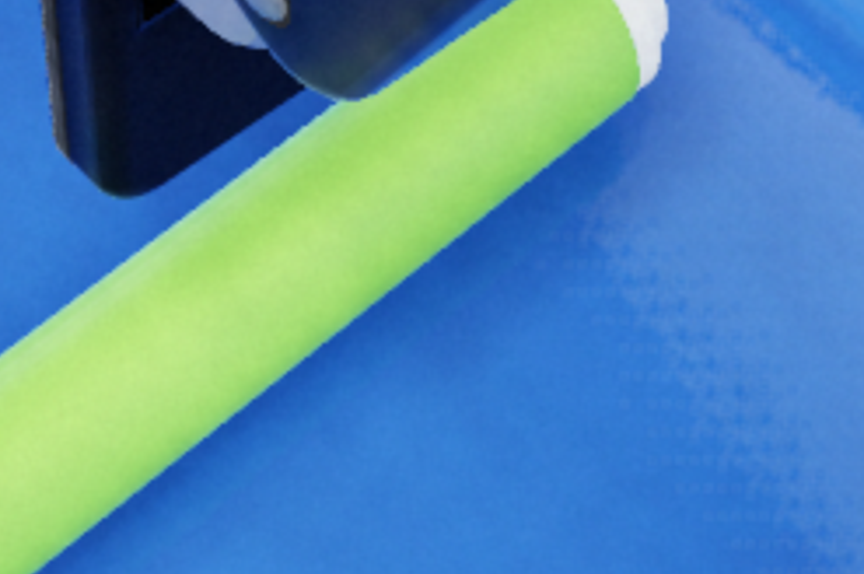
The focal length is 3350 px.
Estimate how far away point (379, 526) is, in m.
0.276
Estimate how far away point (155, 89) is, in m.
0.216
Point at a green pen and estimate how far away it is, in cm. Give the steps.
Pixel: (124, 421)
Endpoints: (135, 255), (247, 405)
Size in pixels = sqrt((247 - 135)**2 + (405 - 255)**2) = 187 px
Real size ~ 1.5 cm
Depth = focal length * real size / size in pixels = 3350 * 1.5 / 187 = 26.9 cm
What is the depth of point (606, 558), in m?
0.275
